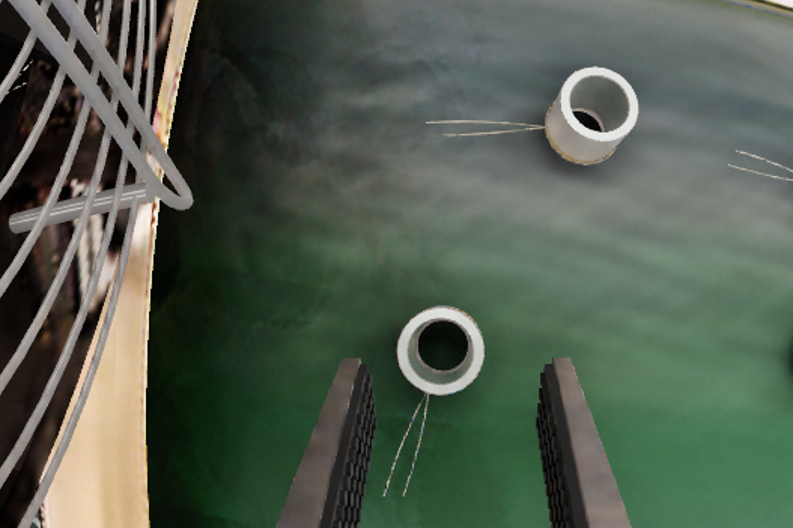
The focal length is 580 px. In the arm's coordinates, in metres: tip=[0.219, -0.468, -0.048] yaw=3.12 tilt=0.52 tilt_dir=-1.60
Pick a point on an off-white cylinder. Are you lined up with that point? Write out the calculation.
Off-white cylinder: pixel (471, 364)
Where the gripper would land: (456, 386)
Gap right in the image ≈ 0.005 m
Gap up in the image ≈ 0.006 m
Image right, in the arm's axes = (cos(yaw), sin(yaw)) = (cos(3.12), sin(3.12)) = (-1.000, 0.022)
Image up, in the arm's axes = (-sin(yaw), cos(yaw)) = (-0.022, -1.000)
Move = gap right × image right + gap up × image up = 0.005 × (-1.000, 0.022) + 0.006 × (-0.022, -1.000) = (-0.005, -0.006) m
New position = tip + move = (0.219, -0.468) + (-0.005, -0.006) = (0.214, -0.474) m
Distance to move = √((-0.005)² + (-0.006)²) = 0.008 m
Lined up (within 0.02 m)? 0.008 < 0.02, so yes
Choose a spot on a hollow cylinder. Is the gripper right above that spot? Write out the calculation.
Hollow cylinder: pixel (605, 98)
Where the gripper would land: (456, 386)
Gap right in the image ≈ 0.049 m
Gap up in the image ≈ 0.092 m
Image right, in the arm's axes = (cos(yaw), sin(yaw)) = (cos(3.12), sin(3.12)) = (-1.000, 0.022)
Image up, in the arm's axes = (-sin(yaw), cos(yaw)) = (-0.022, -1.000)
Move = gap right × image right + gap up × image up = 0.049 × (-1.000, 0.022) + 0.092 × (-0.022, -1.000) = (-0.051, -0.091) m
New position = tip + move = (0.219, -0.468) + (-0.051, -0.091) = (0.168, -0.559) m
Distance to move = √((-0.051)² + (-0.091)²) = 0.104 m
Lined up (within 0.02 m)? 0.104 ≥ 0.02, so no
